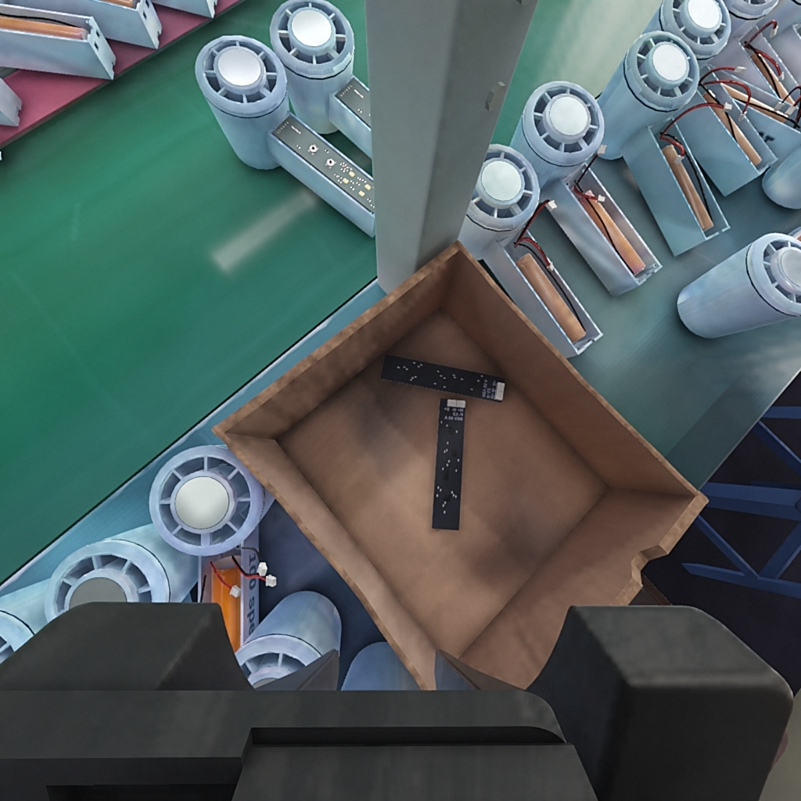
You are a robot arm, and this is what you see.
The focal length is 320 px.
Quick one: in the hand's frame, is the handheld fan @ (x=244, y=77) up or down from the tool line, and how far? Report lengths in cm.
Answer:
The up/down move of the end effector in its own frame that lines it up with the handheld fan @ (x=244, y=77) is 29.7 centimeters up.
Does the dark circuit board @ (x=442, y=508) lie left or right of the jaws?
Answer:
Right.
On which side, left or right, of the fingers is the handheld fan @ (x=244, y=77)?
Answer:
Left, as far as I can tell.
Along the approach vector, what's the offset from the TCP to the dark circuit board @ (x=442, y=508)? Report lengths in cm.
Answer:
The dark circuit board @ (x=442, y=508) is 10.3 centimeters ahead.
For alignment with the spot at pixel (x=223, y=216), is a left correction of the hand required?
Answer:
yes
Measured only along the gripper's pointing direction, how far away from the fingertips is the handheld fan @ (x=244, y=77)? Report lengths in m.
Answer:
Estimated 0.157 meters.
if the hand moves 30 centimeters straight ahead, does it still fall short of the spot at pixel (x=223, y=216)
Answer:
no
